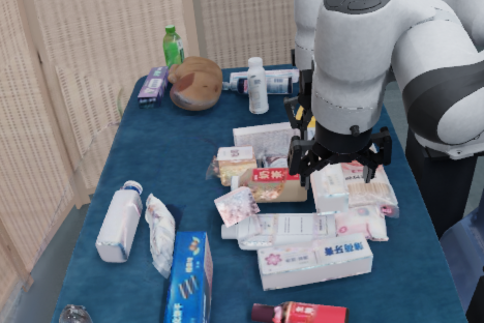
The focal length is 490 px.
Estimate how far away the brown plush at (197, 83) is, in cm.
136.4
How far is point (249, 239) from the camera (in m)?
0.876
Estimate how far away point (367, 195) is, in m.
0.945
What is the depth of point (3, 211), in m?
1.600
